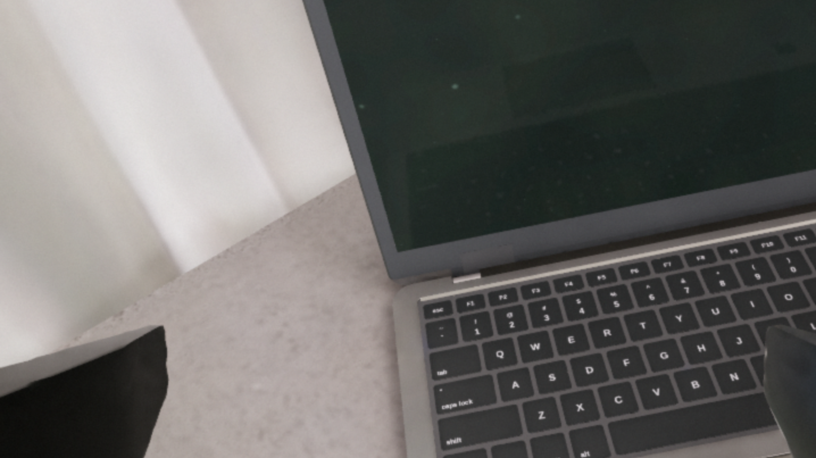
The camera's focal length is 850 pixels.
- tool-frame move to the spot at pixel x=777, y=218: right: 6.9 inches, then down: 2.3 inches, then forward: 12.5 inches
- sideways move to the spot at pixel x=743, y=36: right: 5.2 inches
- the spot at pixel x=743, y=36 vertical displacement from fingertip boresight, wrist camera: up: 1.4 inches
